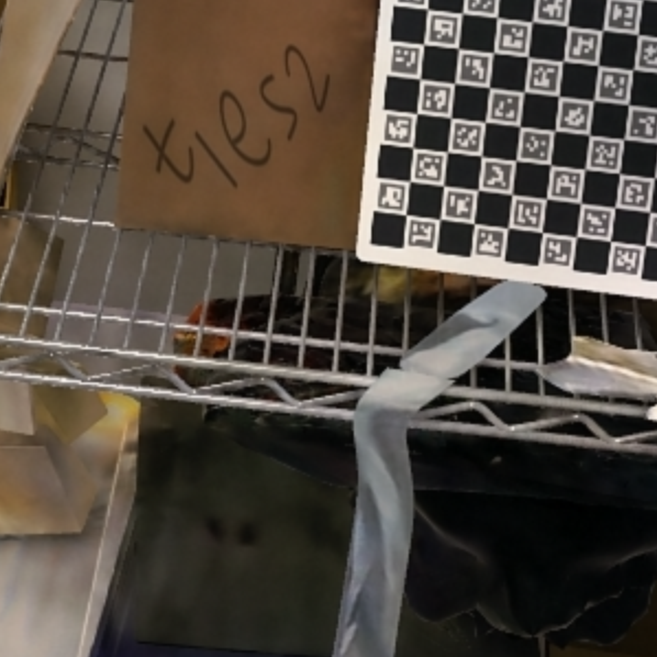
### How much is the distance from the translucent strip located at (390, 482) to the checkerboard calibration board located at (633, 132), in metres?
0.24 m

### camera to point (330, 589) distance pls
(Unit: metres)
1.71 m

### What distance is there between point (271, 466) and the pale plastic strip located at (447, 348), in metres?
0.51 m

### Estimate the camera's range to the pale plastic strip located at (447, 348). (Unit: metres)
1.32 m

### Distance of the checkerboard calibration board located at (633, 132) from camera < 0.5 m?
No

